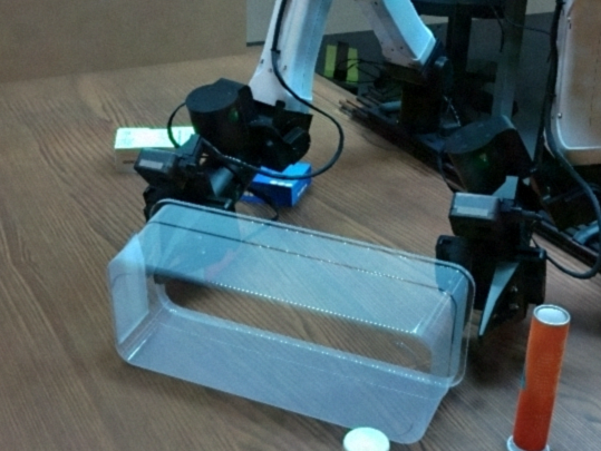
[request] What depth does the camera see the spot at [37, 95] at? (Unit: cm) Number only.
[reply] 147.8
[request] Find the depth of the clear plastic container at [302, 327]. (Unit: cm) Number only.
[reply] 70.5
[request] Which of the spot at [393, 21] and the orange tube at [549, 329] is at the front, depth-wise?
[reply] orange tube at [549, 329]
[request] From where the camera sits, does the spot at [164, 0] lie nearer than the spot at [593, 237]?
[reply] no
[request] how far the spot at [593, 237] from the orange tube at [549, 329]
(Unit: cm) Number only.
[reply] 40.0
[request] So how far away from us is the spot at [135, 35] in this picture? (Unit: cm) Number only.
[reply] 161.0
